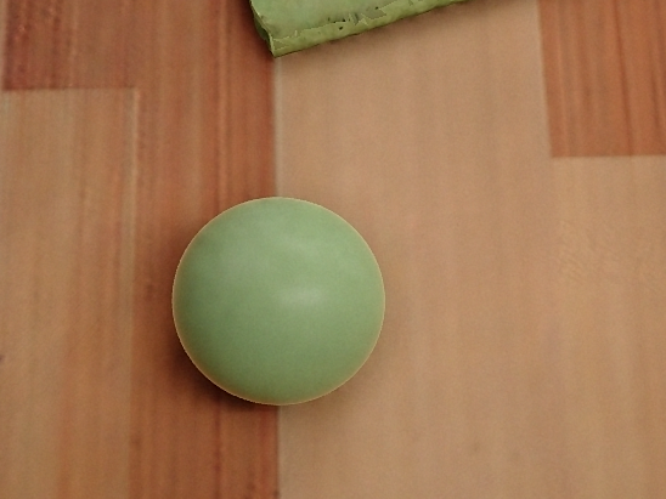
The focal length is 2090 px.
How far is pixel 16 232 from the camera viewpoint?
0.442m

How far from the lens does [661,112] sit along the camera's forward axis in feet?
1.490

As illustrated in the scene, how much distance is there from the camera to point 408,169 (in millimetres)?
448

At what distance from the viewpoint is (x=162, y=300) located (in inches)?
17.13

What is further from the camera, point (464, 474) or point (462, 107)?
point (462, 107)

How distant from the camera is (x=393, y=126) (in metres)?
0.453

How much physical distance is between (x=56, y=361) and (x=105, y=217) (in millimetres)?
34

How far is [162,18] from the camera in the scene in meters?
0.466

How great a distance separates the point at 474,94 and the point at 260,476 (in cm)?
9.9

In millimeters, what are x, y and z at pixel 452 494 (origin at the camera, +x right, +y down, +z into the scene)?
(24, 49, 416)

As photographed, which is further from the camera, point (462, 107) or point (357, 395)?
point (462, 107)

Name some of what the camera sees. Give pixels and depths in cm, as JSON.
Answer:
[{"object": "green ball", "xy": [244, 274], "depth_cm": 39.3}]

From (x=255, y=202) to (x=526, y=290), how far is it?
0.212 ft

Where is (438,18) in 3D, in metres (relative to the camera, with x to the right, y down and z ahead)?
(0.023, -0.051, 0.465)

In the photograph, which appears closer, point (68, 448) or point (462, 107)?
point (68, 448)

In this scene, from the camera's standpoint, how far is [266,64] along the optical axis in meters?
0.460

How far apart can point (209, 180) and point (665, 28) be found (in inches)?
4.21

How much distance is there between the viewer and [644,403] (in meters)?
0.424
